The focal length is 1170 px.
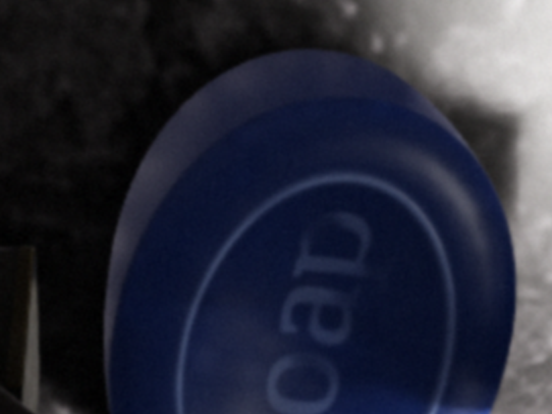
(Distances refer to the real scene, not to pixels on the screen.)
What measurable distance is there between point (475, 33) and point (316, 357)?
0.175 feet

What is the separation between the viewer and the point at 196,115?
0.523 feet

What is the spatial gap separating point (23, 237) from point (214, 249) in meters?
0.042

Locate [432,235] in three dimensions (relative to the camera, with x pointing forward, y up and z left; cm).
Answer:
(15.3, -0.4, -2.0)

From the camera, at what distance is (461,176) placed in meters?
0.151

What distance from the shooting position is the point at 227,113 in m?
0.152

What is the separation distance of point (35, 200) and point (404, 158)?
0.059 m

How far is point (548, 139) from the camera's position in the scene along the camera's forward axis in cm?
18.4

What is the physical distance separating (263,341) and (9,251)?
0.037 meters

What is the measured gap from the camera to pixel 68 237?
0.179 m

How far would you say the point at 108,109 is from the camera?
172 mm

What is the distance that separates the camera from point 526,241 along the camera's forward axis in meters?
0.190

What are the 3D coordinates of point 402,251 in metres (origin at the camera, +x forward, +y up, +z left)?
(0.156, -0.006, -0.016)

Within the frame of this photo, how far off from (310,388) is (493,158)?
1.86 inches

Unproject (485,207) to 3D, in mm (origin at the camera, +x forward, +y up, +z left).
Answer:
(154, 0, -27)

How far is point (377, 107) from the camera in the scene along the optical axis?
0.148m

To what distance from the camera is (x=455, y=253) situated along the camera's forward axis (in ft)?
0.507
